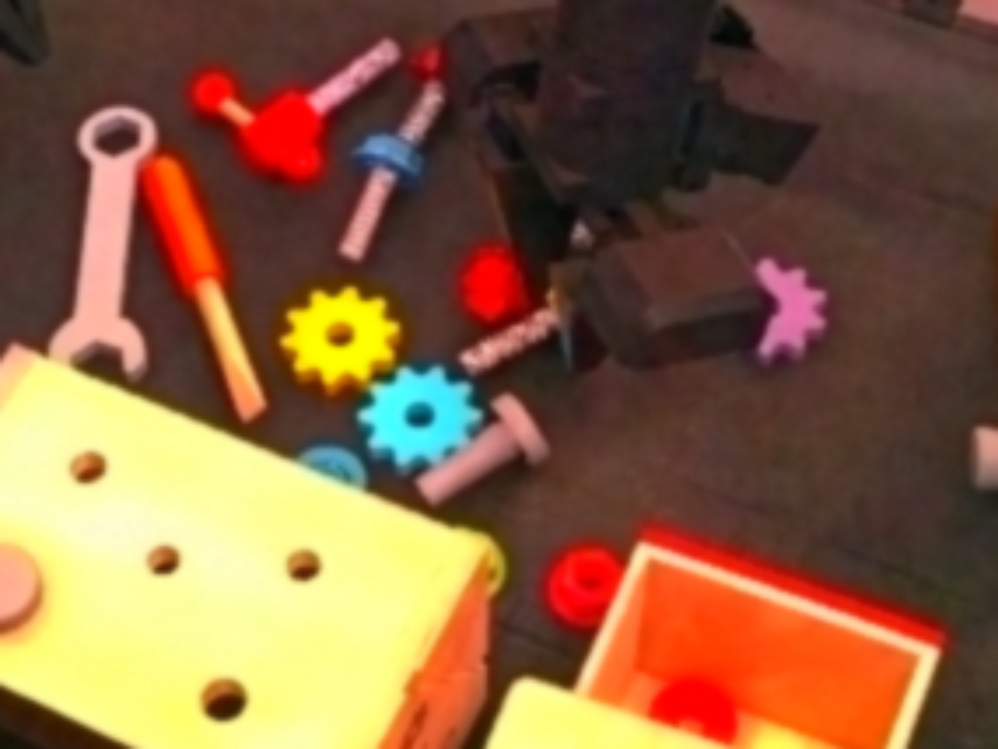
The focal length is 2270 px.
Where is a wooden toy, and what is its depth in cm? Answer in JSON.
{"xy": [306, 631], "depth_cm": 80.3}
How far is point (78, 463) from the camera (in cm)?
86.1
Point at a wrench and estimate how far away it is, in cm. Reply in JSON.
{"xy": [96, 278], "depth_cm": 105.6}
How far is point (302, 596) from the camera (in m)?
0.812
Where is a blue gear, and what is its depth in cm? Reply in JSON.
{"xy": [383, 432], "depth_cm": 99.2}
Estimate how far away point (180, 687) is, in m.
0.793
